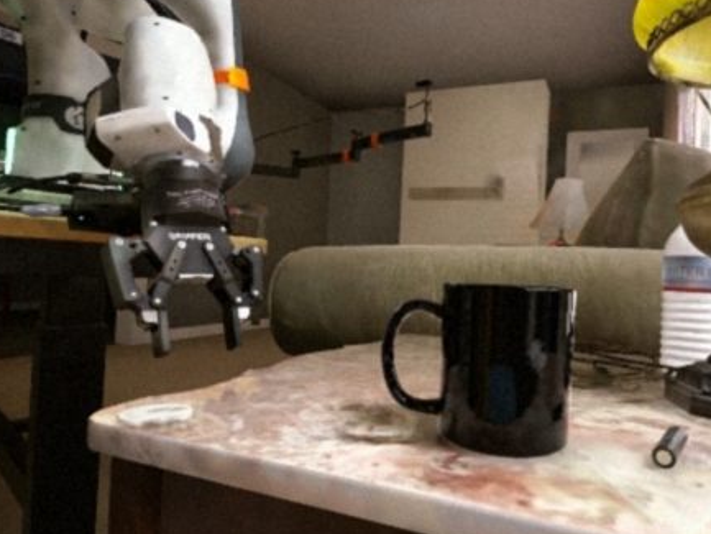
measured depth of the small battery at 674,437 (centimeters)	26.0
dist the small battery at 674,437 to the spot at 181,4 (centimeters)	66.3
the black mug at 511,363 observed depth (centimeters)	26.0
